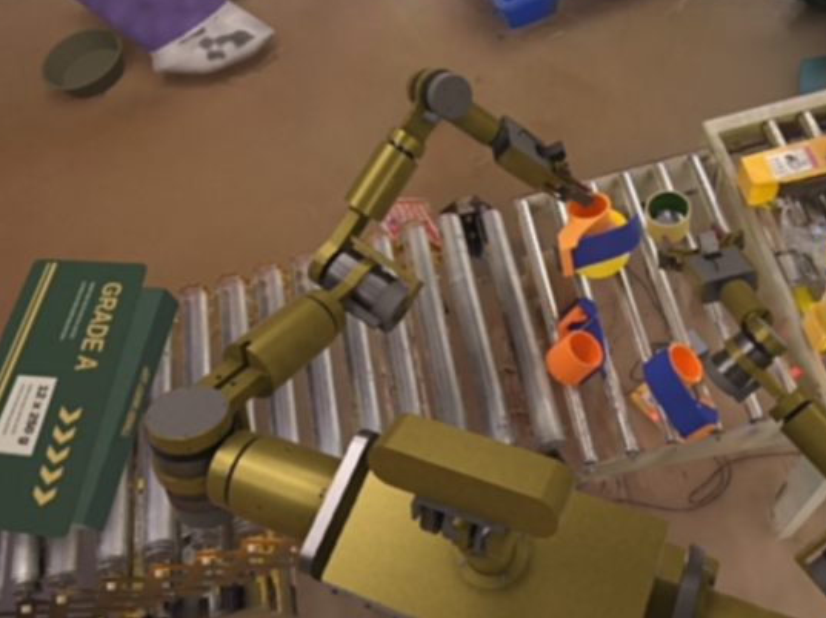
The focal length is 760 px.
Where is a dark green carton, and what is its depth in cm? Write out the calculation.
Pixel: (9, 455)
Edge pixels: (10, 531), (100, 261)
Span in pixels = √((100 − 10)² + (531 − 261)²) = 285 px
Actual span ≈ 50.7 cm
Depth = focal length × actual span ÷ span in pixels = 760 × 50.7 ÷ 285 = 135.2 cm
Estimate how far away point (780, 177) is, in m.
1.364
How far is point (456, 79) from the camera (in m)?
1.059
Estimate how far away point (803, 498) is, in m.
1.501
